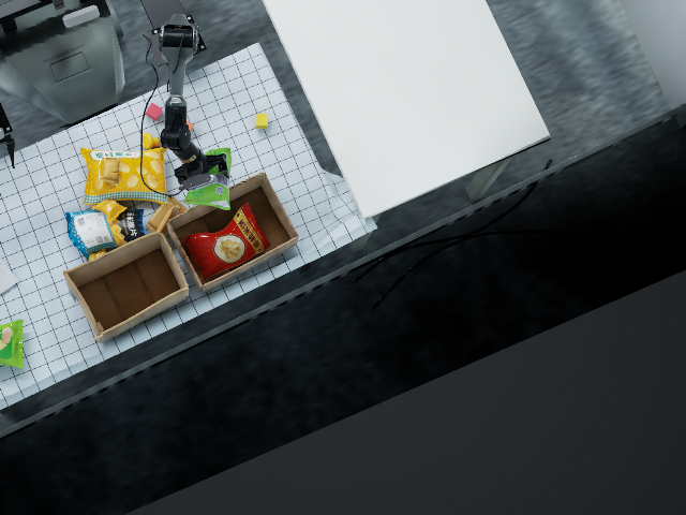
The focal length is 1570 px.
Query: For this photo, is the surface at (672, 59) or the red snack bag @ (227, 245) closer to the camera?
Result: The red snack bag @ (227, 245).
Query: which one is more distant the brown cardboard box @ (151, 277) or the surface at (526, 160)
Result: The surface at (526, 160).
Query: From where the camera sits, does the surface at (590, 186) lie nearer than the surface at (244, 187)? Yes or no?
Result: No.
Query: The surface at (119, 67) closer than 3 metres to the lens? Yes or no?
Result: No.
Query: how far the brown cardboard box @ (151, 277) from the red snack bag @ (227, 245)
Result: 0.24 metres.
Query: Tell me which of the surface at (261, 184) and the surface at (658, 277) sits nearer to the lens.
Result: The surface at (261, 184).
